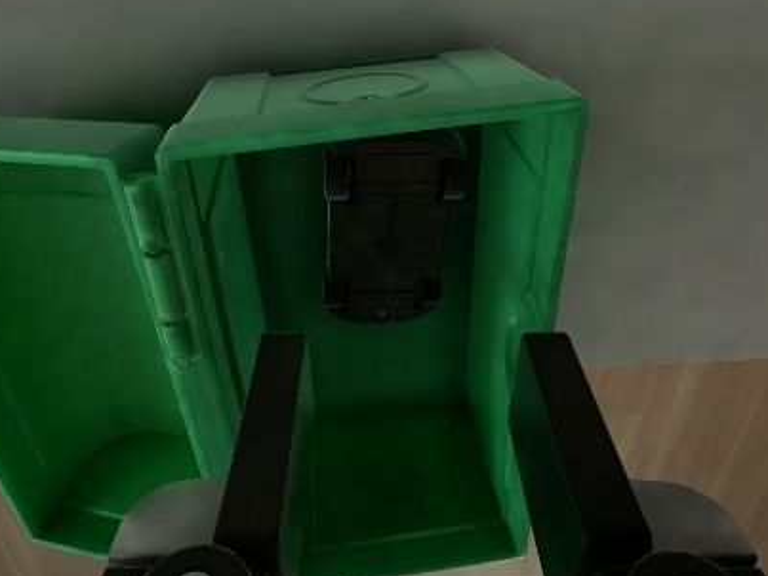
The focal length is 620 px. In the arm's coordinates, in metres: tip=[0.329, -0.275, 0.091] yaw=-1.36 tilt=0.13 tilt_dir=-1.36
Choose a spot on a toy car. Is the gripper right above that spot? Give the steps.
Toy car: pixel (425, 168)
Spot straight below the gripper: (367, 218)
Error right in the image ≈ 0.013 m
Error up in the image ≈ 0.015 m
Image right, in the arm's axes = (cos(yaw), sin(yaw)) = (cos(-1.36), sin(-1.36)) = (0.209, -0.978)
Image up, in the arm's axes = (-sin(yaw), cos(yaw)) = (0.978, 0.209)
Move = error right × image right + error up × image up = 0.013 × (0.209, -0.978) + 0.015 × (0.978, 0.209) = (0.017, -0.010) m
Target = tip + move = (0.329, -0.275) + (0.017, -0.010) = (0.346, -0.285) m
Length of the move = √(0.017² + (-0.010)²) = 0.01972 m
Lined up (within 0.02 m)? 0.01972 < 0.02, so yes
